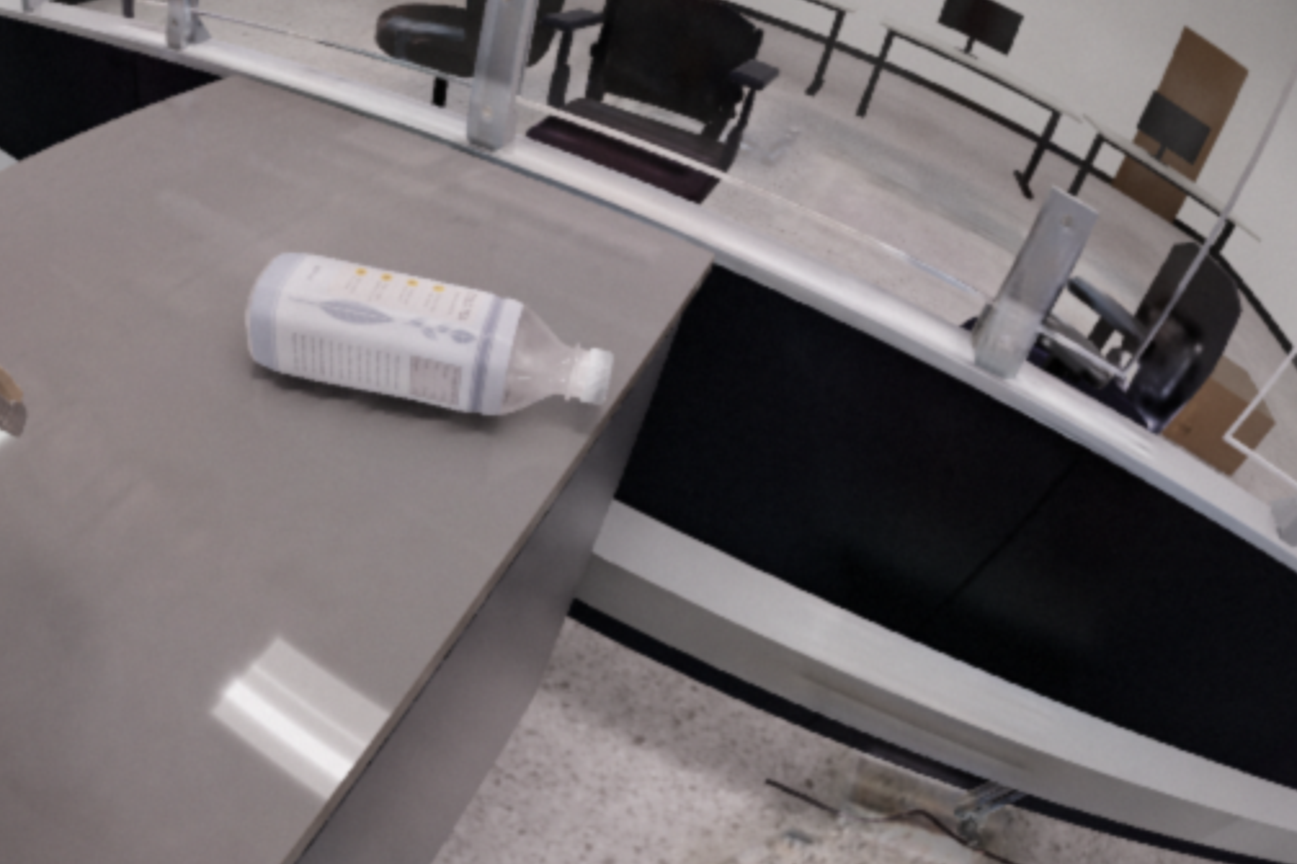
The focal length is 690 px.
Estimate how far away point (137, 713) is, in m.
0.214
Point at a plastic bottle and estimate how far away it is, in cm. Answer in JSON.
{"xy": [313, 333], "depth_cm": 34.3}
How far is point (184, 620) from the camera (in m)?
0.251
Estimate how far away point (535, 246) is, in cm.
53.5
